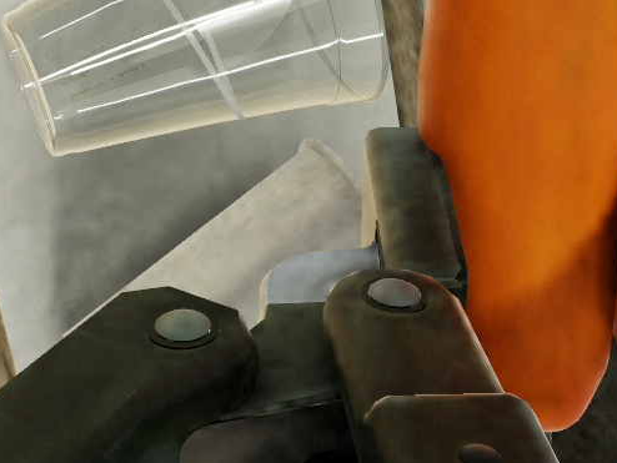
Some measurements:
Operator: What's the camera's distance to point (330, 211)?
A. 28.4 inches
B. 41.6 inches
C. 13.3 inches
D. 19.4 inches
Robot: D.
Operator: How far into the scene is point (452, 157), counting from the camera?
A. 28.0 inches
B. 59.6 inches
C. 6.2 inches
D. 13.2 inches
Robot: C.
Operator: Does point (79, 423) sit beyond the 7 inches mark from the camera?
A. No
B. Yes
Robot: A.
